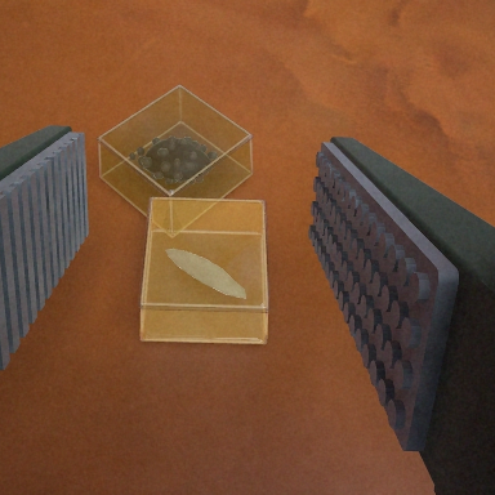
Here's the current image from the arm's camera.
The spot at (92, 156) sits 5.5 cm from the gripper's fingertips.
Looking at the spot at (282, 232) and the spot at (71, 35), the one closer to the robot's fingers is the spot at (282, 232).
